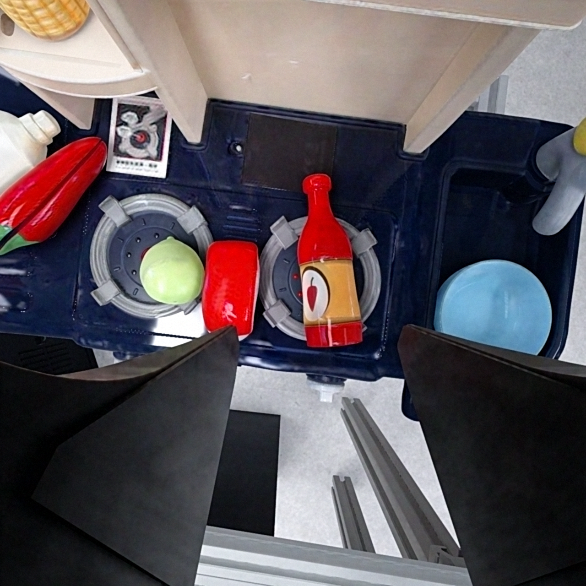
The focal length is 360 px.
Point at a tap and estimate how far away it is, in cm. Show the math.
Location: (569, 168)
Edge pixels: (557, 232), (563, 133)
Span in the image = √((563 − 557)² + (232 − 133)²) = 99 px
Physical span ≈ 6.0 cm
Depth = focal length × physical span / span in the image = 360 × 6.0 / 99 = 21.8 cm
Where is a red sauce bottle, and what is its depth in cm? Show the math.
Location: (336, 279)
Edge pixels: (319, 173), (334, 345)
Span in the image = √((334 − 319)² + (345 − 173)²) = 173 px
Physical span ≈ 9.8 cm
Depth = focal length × physical span / span in the image = 360 × 9.8 / 173 = 20.4 cm
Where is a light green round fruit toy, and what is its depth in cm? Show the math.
Location: (179, 273)
Edge pixels: (154, 244), (188, 301)
Span in the image = √((188 − 154)² + (301 − 244)²) = 66 px
Physical span ≈ 3.7 cm
Depth = focal length × physical span / span in the image = 360 × 3.7 / 66 = 20.2 cm
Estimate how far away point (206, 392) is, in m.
0.085
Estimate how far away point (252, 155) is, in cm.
23.4
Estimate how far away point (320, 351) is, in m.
0.234
